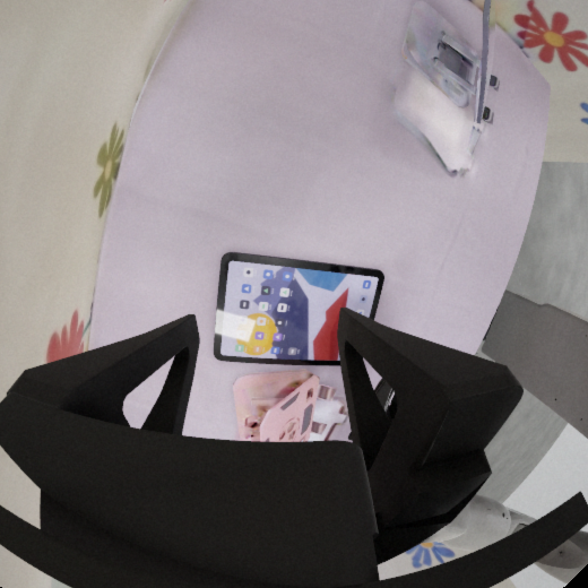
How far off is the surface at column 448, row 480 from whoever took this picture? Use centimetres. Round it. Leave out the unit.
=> 5
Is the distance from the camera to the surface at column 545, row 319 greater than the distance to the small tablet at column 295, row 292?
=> Yes.
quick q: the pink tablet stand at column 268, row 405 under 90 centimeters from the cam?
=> Yes.
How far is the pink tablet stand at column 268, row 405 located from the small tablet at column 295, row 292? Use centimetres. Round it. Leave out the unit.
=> 17
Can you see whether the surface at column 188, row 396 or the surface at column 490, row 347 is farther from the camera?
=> surface at column 490, row 347
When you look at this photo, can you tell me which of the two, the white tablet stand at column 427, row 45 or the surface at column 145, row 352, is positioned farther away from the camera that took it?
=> white tablet stand at column 427, row 45
